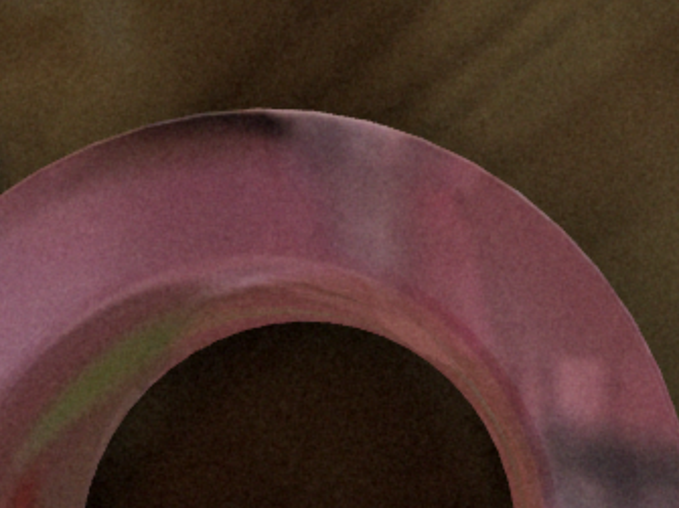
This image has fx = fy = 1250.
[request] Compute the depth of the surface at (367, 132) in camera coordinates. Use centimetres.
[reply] About 9.9 cm from the camera.
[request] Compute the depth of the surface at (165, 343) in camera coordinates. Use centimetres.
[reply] 12.3 cm.
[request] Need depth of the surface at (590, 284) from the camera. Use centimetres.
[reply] The surface at (590, 284) sits about 9.7 cm away.
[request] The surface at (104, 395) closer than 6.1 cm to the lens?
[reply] No.
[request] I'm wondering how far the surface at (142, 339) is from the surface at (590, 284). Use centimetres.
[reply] Estimated: 4.3 cm.
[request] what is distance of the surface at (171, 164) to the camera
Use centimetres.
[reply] Estimated at 10.0 cm.
